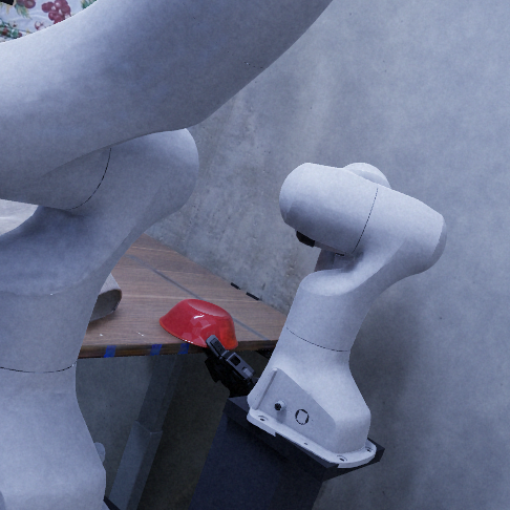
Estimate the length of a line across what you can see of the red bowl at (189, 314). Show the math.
True span ≈ 13.7 cm
Edges: (167, 312), (235, 334)
Apparent span = √((235 - 167)² + (334 - 312)²) = 71 px
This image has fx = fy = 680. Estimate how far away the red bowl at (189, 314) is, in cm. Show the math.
Distance = focal length · true span / apparent span = 680 · 13.7 / 71 = 131.2 cm
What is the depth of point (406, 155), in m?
1.53
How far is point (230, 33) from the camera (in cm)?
45.0
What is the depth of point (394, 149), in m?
1.55
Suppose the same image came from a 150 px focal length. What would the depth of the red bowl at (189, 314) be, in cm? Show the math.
Distance = focal length · true span / apparent span = 150 · 13.7 / 71 = 28.9 cm
